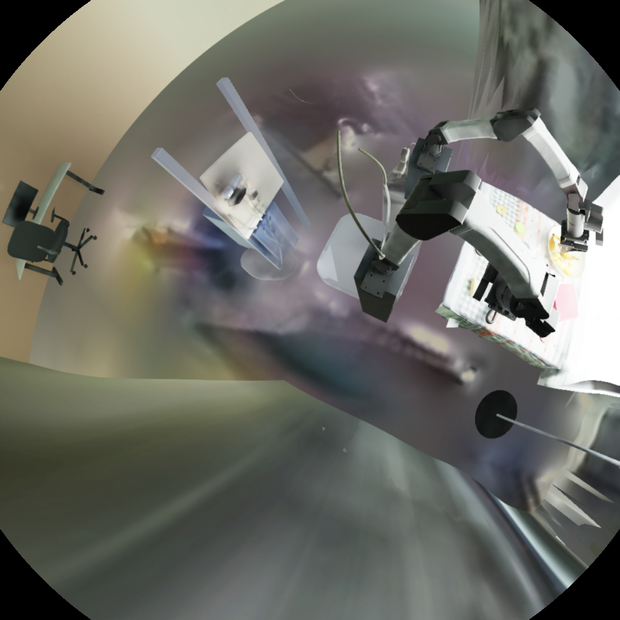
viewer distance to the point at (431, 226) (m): 0.328
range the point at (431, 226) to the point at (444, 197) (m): 0.061
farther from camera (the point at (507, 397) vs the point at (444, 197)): point at (507, 397)
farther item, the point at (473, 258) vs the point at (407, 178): point at (407, 178)
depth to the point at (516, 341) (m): 0.611
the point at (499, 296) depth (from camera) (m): 0.444
